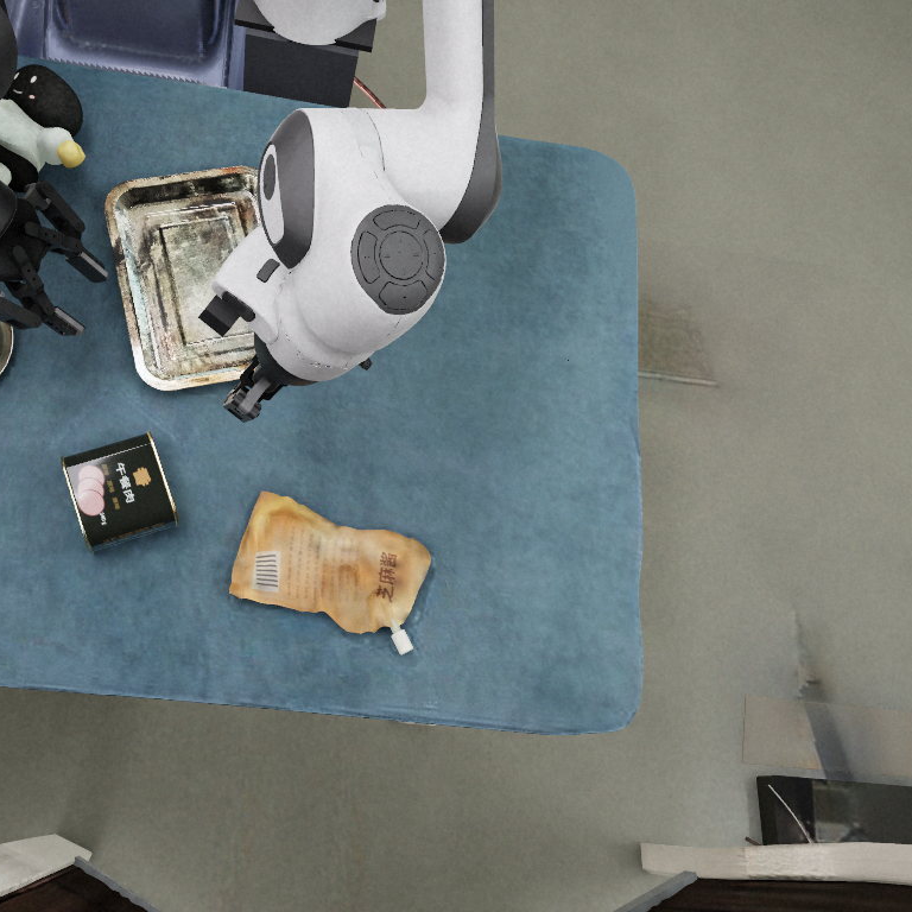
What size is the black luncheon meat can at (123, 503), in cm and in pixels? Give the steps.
True span ≈ 9.5 cm
Edges: (105, 445), (134, 537)
Apparent span = √((134 - 105)² + (537 - 445)²) = 96 px
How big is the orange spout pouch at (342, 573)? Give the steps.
True span ≈ 18.5 cm
Edges: (242, 540), (415, 598)
Apparent span = √((415 - 242)² + (598 - 540)²) = 182 px
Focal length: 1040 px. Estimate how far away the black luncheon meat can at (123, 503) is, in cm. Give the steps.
Depth = focal length × true span / apparent span = 1040 × 9.5 / 96 = 102.9 cm
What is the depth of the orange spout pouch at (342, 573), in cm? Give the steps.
Depth = focal length × true span / apparent span = 1040 × 18.5 / 182 = 105.7 cm
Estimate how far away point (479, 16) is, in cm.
72.1
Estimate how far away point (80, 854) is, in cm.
149.0
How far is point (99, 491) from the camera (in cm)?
100.2
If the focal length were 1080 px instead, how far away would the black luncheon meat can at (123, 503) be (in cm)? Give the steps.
Depth = focal length × true span / apparent span = 1080 × 9.5 / 96 = 106.9 cm
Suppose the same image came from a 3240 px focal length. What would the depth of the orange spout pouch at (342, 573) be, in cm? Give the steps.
Depth = focal length × true span / apparent span = 3240 × 18.5 / 182 = 329.3 cm
